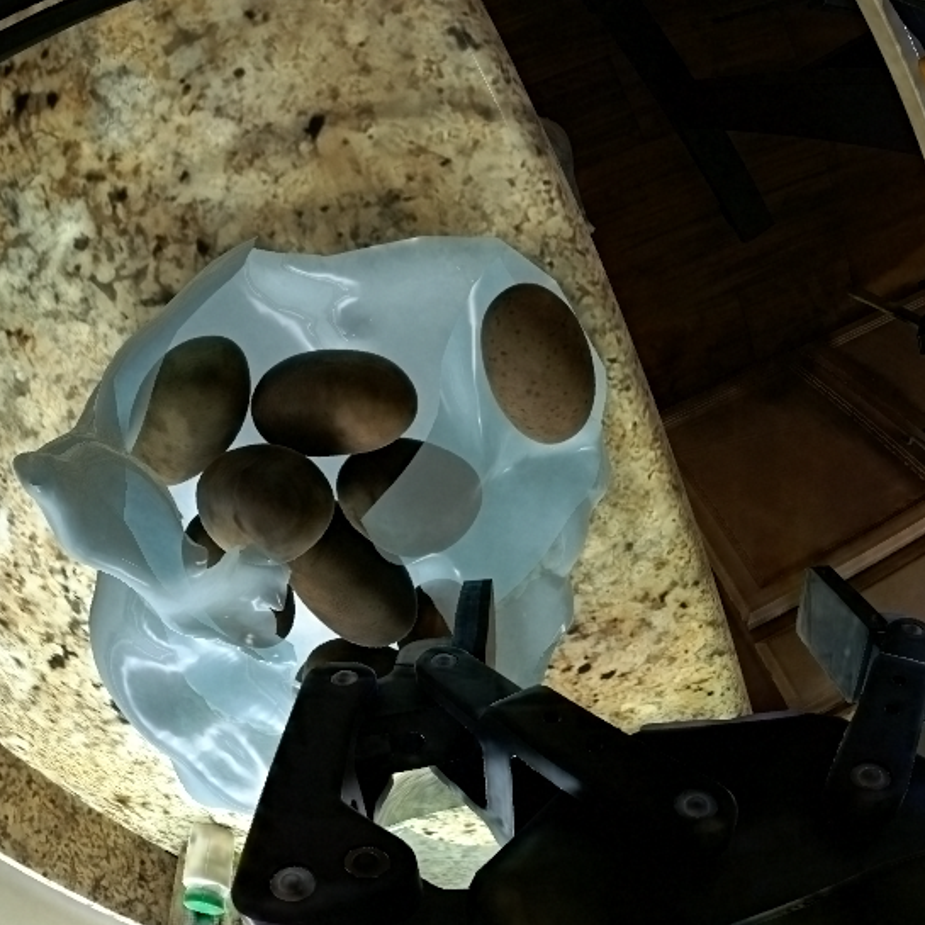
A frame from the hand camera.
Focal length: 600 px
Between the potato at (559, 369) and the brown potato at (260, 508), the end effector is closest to the potato.
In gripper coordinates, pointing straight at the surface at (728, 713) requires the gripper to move down.
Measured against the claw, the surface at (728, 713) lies right.
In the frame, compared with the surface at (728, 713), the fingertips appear higher.
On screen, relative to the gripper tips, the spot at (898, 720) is lower.
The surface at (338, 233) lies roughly 7.2 in from the fingertips.
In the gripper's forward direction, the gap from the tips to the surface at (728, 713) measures 9.7 in.
